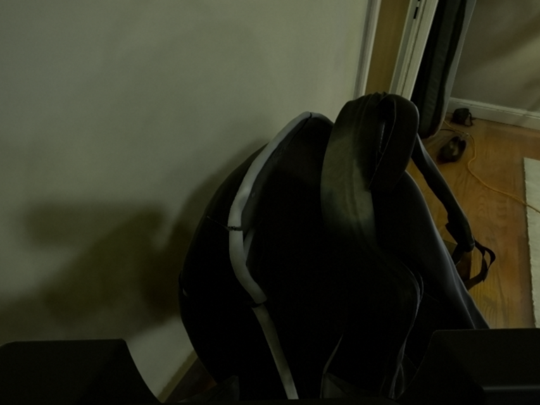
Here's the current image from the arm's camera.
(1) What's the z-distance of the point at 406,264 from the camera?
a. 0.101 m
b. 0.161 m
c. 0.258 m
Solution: b
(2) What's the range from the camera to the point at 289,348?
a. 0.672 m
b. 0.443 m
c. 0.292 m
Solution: c
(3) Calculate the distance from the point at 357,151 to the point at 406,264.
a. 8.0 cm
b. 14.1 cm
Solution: a
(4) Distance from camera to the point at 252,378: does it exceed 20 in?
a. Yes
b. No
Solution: b
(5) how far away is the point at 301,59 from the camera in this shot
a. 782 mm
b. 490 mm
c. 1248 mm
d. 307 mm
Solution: b
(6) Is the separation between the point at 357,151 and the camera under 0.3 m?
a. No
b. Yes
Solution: b
